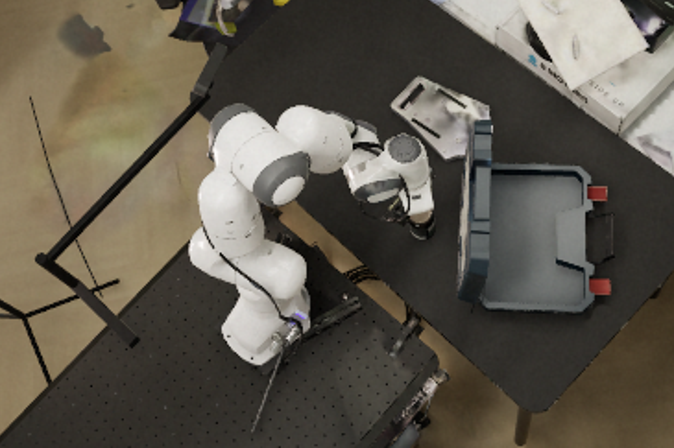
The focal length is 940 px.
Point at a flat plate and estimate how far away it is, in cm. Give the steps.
Position in the image: (447, 117)
Edge pixels: (421, 136), (461, 94)
Apparent size = sqrt((461 - 421)^2 + (136 - 94)^2) = 58 px
True size: about 16.2 cm
Depth = focal length * true size / apparent size = 940 * 16.2 / 58 = 262.6 cm
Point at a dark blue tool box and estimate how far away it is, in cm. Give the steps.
Position in the image: (499, 216)
Edge pixels: (459, 216), (612, 219)
Apparent size = sqrt((612 - 459)^2 + (219 - 216)^2) = 153 px
True size: about 37.9 cm
Depth = focal length * true size / apparent size = 940 * 37.9 / 153 = 232.8 cm
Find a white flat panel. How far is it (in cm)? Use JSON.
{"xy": [588, 43], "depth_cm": 236.6}
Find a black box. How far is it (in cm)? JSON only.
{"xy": [661, 15], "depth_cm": 234.3}
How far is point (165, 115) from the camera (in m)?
3.554
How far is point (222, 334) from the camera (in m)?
2.242
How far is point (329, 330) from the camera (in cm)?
224.9
